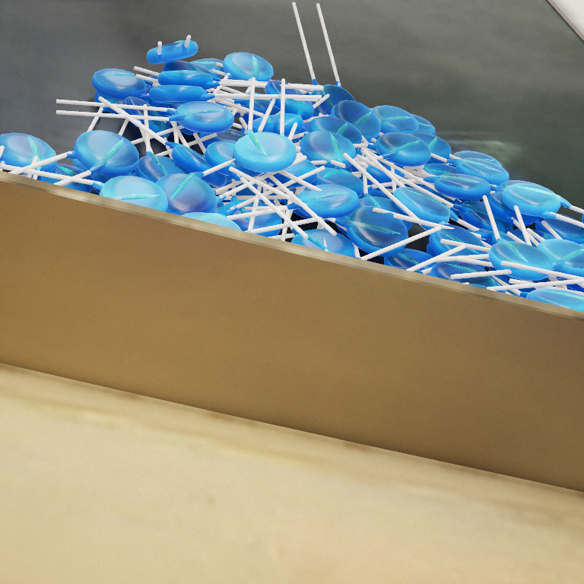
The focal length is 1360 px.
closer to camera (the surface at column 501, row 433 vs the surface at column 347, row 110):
The surface at column 501, row 433
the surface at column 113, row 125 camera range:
33.2 cm
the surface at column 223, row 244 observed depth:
20.5 cm
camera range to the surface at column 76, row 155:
27.9 cm
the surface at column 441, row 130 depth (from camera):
38.8 cm
